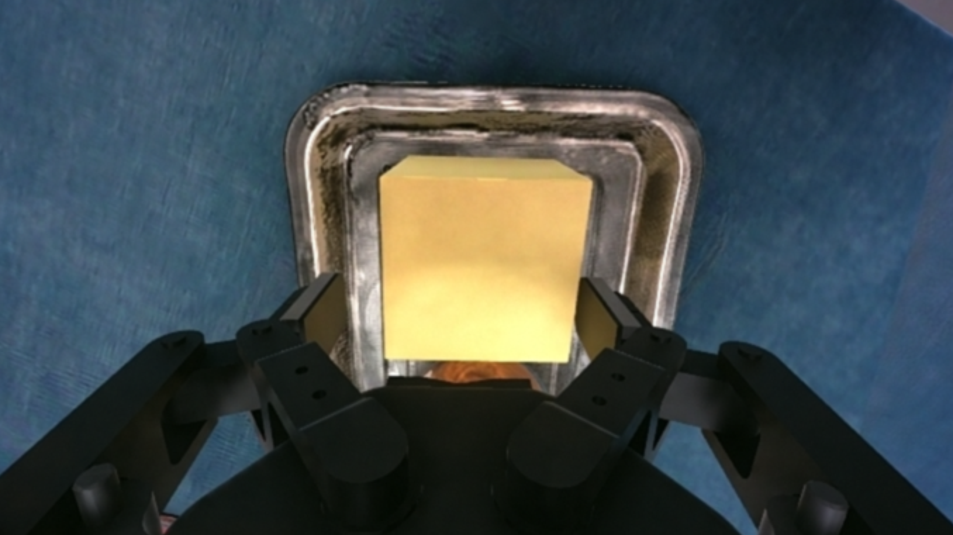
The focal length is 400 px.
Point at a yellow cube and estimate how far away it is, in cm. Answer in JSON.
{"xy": [494, 282], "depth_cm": 14.1}
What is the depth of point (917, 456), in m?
0.244
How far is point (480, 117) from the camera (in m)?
0.180
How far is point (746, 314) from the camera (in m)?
0.220
